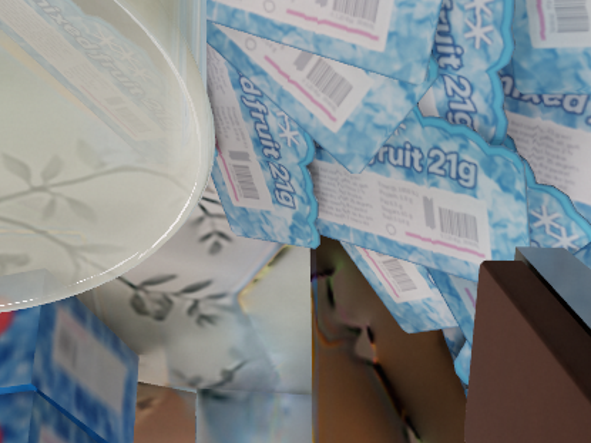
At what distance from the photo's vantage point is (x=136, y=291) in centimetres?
77.3

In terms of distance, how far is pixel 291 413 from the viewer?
0.917 metres

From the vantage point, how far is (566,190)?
43.6 centimetres

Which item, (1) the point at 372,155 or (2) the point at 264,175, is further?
(2) the point at 264,175

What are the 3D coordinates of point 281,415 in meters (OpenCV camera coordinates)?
(-0.012, 0.162, 0.914)

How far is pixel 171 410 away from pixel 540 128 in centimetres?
62.3

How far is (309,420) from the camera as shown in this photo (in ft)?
3.006

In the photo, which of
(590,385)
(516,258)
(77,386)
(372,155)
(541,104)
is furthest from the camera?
(77,386)

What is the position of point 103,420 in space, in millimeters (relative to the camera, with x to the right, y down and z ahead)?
(-139, 145, 787)

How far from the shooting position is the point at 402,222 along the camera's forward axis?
1.554 feet

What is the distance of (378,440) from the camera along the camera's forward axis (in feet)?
1.725

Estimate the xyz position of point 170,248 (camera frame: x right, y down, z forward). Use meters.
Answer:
(-0.083, 0.018, 0.723)

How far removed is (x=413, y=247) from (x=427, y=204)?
25 mm

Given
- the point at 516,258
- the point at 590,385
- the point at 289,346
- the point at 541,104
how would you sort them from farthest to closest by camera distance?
the point at 289,346
the point at 541,104
the point at 516,258
the point at 590,385

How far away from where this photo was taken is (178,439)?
1039 mm

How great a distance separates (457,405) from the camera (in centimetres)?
57.1

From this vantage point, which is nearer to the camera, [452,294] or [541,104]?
[541,104]

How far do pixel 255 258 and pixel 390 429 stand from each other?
227mm

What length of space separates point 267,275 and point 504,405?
68.1cm

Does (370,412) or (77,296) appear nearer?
(370,412)

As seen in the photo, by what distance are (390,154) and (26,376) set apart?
347 mm

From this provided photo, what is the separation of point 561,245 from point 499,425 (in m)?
0.383

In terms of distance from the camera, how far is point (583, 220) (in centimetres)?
43.7
